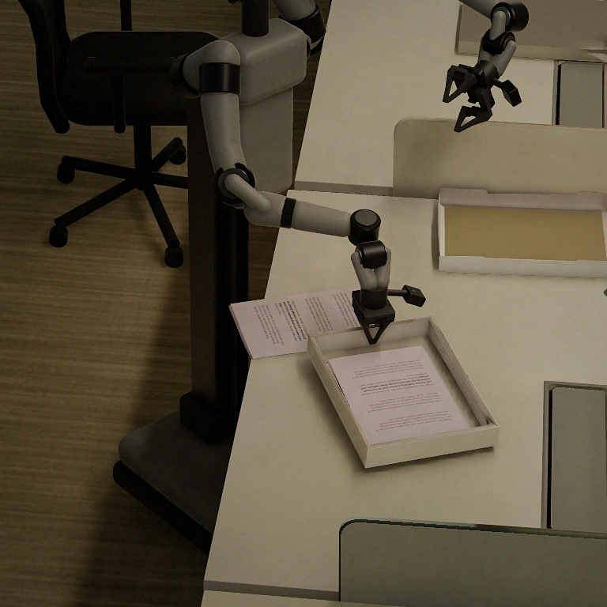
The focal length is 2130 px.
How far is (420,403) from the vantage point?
4.31 meters

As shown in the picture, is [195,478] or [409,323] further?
[195,478]

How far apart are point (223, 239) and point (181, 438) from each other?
60.1 cm

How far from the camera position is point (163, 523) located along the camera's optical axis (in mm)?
5345

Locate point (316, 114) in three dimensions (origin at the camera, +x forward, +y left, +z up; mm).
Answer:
(5317, -32, 469)

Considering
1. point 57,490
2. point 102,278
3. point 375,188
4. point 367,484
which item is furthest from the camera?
point 102,278

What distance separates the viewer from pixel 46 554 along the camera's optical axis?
17.203 ft

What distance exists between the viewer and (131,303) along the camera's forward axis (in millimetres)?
6136

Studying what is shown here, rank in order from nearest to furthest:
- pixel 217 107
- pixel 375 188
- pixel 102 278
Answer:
pixel 217 107
pixel 375 188
pixel 102 278

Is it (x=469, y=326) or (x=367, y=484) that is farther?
(x=469, y=326)

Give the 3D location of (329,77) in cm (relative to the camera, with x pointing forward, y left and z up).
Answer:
(547.5, -6.8, 57.9)

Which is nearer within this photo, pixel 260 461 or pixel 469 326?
pixel 260 461

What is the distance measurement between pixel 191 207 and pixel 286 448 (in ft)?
3.05

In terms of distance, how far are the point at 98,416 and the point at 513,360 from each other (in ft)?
5.15

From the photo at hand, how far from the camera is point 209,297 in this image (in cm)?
507.2

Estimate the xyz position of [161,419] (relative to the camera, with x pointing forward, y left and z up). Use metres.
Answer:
(5.363, 0.356, -0.291)

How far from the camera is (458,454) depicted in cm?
423.1

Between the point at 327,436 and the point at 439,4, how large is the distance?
75.58 inches

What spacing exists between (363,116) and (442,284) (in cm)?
74.1

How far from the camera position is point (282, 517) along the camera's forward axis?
4.07m

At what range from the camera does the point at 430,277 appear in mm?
4746

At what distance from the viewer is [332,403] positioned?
4.36 metres

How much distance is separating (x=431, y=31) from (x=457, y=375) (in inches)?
62.47
